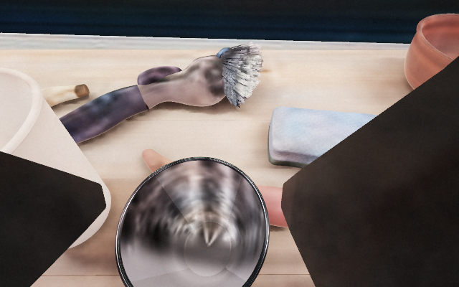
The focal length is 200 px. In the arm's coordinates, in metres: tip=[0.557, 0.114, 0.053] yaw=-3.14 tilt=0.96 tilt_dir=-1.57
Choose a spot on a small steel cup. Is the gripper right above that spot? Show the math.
Small steel cup: pixel (159, 237)
Where the gripper would land: (209, 237)
Error right in the image: about -0.027 m
Error up in the image: about -0.007 m
Image right, in the arm's axes = (cos(yaw), sin(yaw)) = (cos(-3.14), sin(-3.14)) = (-1.000, -0.002)
Image up, in the arm's axes = (-sin(yaw), cos(yaw)) = (0.002, -1.000)
Move = error right * image right + error up * image up = -0.027 * (-1.000, -0.002) + (-0.007) * (0.002, -1.000) = (0.027, 0.007) m
New position = tip + move = (0.557, 0.114) + (0.027, 0.007) = (0.584, 0.121) m
Length of the move = sqrt(0.027^2 + 0.007^2) = 0.028 m
Lined up (within 0.02 m)? 0.028 >= 0.02, so no
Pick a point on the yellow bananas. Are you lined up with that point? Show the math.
Yellow bananas: pixel (57, 92)
Where the gripper would land: (209, 237)
Error right in the image: about -0.186 m
Error up in the image: about 0.154 m
Image right, in the arm's axes = (cos(yaw), sin(yaw)) = (cos(-3.14), sin(-3.14)) = (-1.000, -0.002)
Image up, in the arm's axes = (-sin(yaw), cos(yaw)) = (0.002, -1.000)
Move = error right * image right + error up * image up = -0.186 * (-1.000, -0.002) + 0.154 * (0.002, -1.000) = (0.186, -0.154) m
New position = tip + move = (0.557, 0.114) + (0.186, -0.154) = (0.743, -0.040) m
Length of the move = sqrt(0.186^2 + (-0.154)^2) = 0.241 m
Lined up (within 0.02 m)? 0.241 >= 0.02, so no
